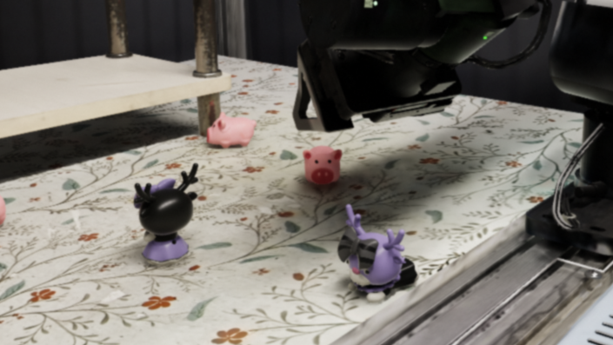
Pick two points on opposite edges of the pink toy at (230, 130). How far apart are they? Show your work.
Real size ≈ 4.1 cm
Endpoints: (211, 126), (252, 136)
Size in pixels = √((252 − 211)² + (136 − 126)²) = 42 px
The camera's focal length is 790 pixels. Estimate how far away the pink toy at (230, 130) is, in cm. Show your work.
Distance = focal length × real size / size in pixels = 790 × 4.1 / 42 = 77.1 cm
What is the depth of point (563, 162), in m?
0.75
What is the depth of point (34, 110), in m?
0.66
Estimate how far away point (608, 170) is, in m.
0.60
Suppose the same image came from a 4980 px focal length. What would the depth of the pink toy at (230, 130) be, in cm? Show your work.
Distance = focal length × real size / size in pixels = 4980 × 4.1 / 42 = 486.1 cm
